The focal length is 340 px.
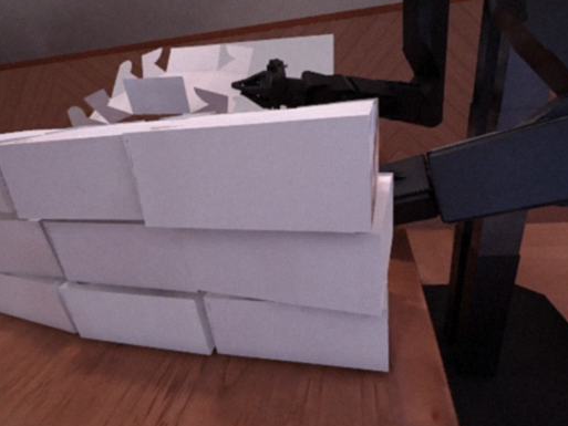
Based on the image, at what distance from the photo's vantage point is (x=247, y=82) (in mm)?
702

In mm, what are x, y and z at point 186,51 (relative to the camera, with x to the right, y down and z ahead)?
(-217, -356, 755)

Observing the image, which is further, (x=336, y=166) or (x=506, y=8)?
(x=506, y=8)

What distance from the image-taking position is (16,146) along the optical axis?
0.28m

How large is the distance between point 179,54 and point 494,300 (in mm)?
874

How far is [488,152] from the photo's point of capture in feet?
1.15

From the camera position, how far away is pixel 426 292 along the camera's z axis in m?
1.13

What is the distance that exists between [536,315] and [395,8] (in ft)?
4.94

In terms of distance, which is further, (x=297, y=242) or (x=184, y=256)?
(x=184, y=256)

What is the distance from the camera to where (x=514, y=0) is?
34.3 centimetres

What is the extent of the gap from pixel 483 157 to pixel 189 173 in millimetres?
301

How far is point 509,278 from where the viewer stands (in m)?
0.70

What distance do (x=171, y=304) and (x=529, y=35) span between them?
1.456 ft

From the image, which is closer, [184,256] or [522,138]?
[184,256]

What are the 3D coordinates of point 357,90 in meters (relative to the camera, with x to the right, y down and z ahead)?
(0.158, -0.267, 0.745)

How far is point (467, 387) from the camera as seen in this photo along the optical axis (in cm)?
80.3

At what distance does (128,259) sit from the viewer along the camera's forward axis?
313 mm
